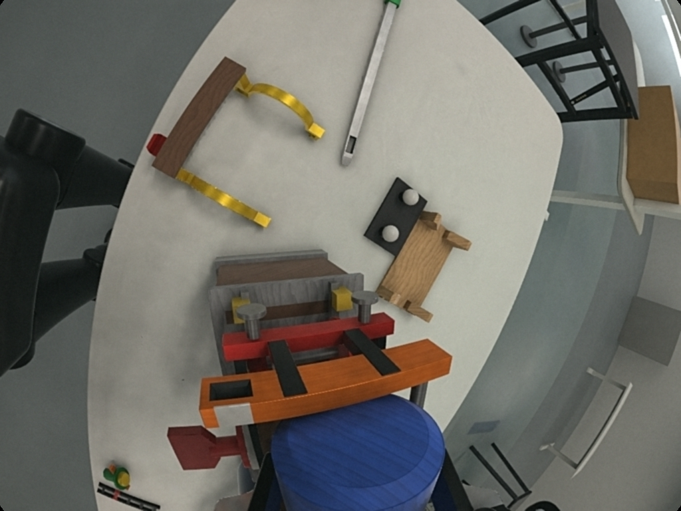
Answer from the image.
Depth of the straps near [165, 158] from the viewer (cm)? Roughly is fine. Approximately 20 cm
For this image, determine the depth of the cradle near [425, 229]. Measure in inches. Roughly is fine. Approximately 14 in
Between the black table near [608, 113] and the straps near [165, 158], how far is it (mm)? Approximately 1320 mm
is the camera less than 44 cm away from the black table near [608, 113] Nope
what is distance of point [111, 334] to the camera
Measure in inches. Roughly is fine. Approximately 10 in
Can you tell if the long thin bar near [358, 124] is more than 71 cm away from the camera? Nope
